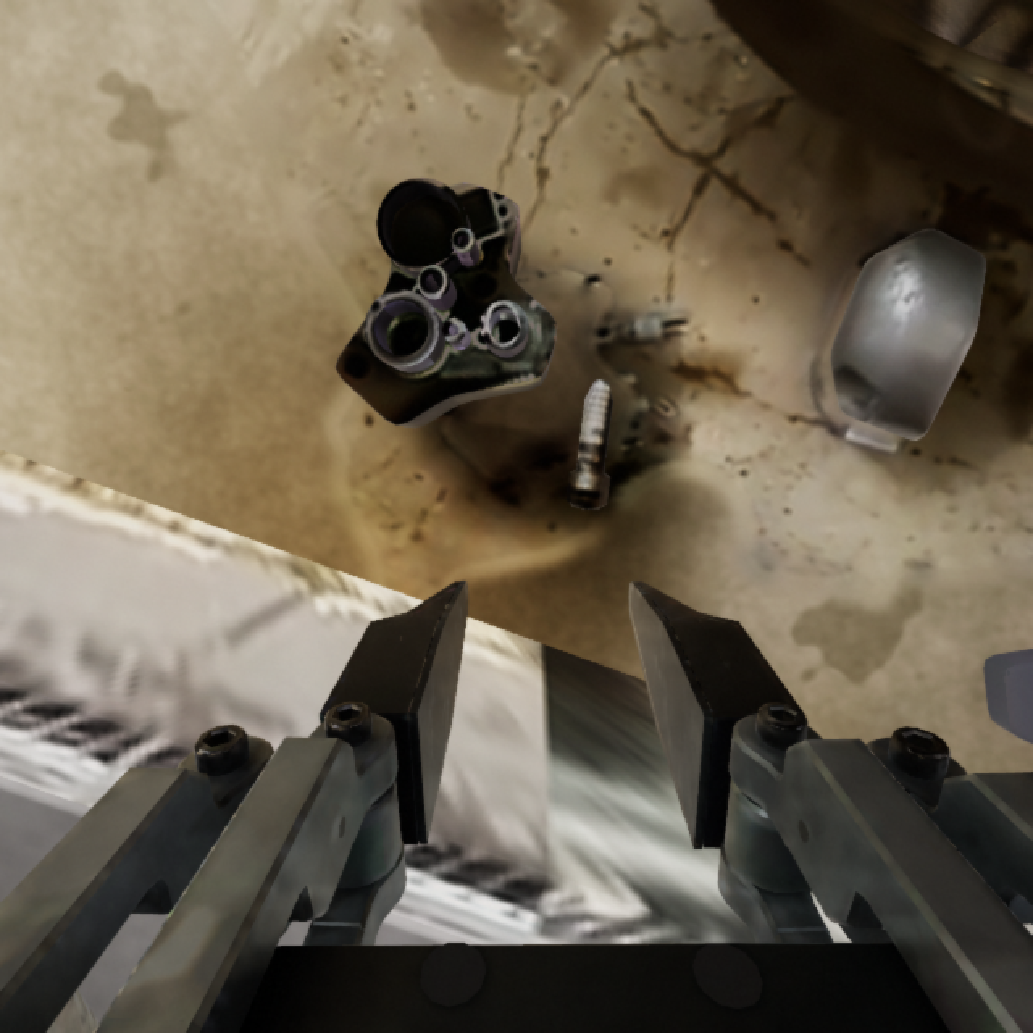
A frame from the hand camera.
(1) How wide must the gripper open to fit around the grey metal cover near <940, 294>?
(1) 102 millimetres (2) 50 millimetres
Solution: 2
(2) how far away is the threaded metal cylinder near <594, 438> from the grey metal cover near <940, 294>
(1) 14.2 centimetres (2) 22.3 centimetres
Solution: 1
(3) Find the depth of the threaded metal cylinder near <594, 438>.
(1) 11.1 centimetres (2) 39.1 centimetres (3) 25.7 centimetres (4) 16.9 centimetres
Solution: 3
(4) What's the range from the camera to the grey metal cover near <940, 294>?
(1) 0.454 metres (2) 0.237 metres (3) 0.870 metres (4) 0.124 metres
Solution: 2
